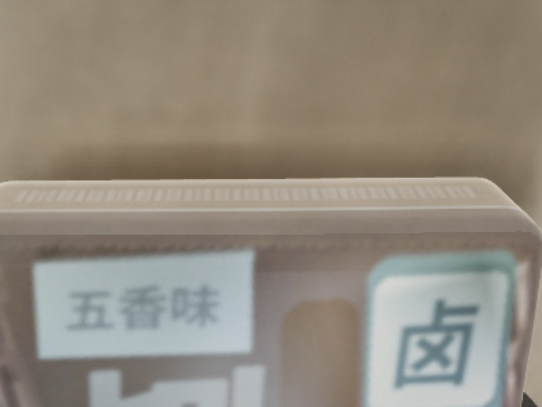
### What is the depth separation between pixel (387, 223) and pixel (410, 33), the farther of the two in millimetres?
34mm

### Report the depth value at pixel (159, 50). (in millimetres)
152mm

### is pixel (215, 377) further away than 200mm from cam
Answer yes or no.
no

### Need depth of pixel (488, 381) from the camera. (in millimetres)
124mm

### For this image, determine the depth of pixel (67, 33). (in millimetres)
150mm

